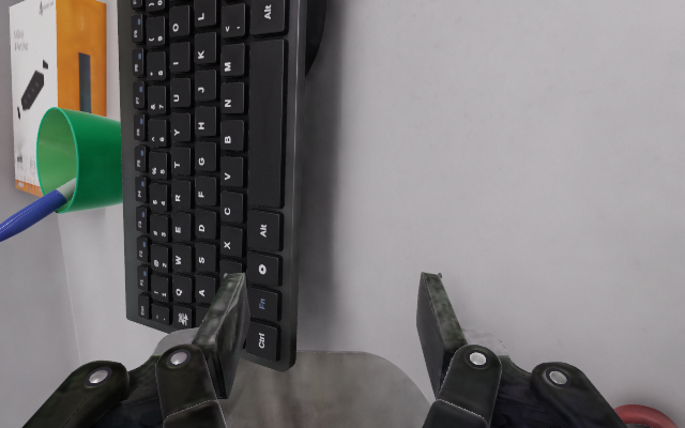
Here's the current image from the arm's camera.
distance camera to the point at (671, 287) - 156 mm
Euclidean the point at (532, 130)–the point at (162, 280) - 218 mm
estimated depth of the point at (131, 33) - 243 mm
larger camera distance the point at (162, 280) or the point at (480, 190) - The point at (162, 280)
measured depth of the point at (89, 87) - 398 mm
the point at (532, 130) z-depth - 181 mm
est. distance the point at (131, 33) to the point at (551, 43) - 227 mm
